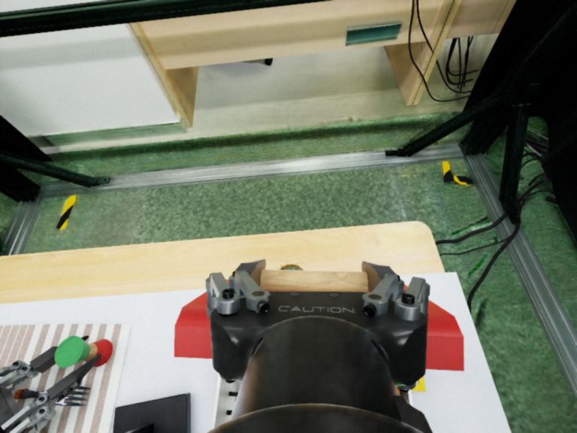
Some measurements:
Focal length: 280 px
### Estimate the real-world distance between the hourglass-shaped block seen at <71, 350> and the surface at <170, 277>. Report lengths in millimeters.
154 mm

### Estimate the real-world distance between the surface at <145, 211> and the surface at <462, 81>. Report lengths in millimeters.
1649 mm

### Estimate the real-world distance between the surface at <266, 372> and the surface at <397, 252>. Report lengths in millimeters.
429 mm

